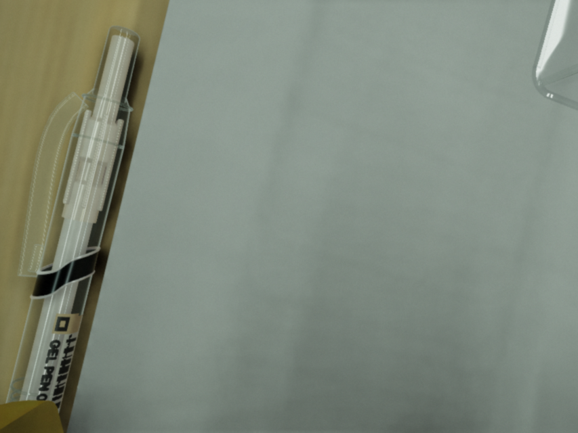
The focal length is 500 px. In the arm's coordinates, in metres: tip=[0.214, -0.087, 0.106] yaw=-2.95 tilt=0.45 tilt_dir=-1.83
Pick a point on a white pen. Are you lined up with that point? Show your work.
White pen: pixel (89, 175)
Spot straight below the gripper: (304, 389)
Offset right in the image ≈ -0.046 m
Offset up in the image ≈ 0.046 m
Image right, in the arm's axes = (cos(yaw), sin(yaw)) = (cos(-2.95), sin(-2.95)) = (-0.982, -0.190)
Image up, in the arm's axes = (-sin(yaw), cos(yaw)) = (0.190, -0.982)
Move = offset right × image right + offset up × image up = -0.046 × (-0.982, -0.190) + 0.046 × (0.190, -0.982) = (0.054, -0.036) m
Target = tip + move = (0.214, -0.087) + (0.054, -0.036) = (0.268, -0.123) m
Length of the move = √(0.054² + (-0.036)²) = 0.065 m
Lined up (within 0.02 m)? 0.065 ≥ 0.02, so no
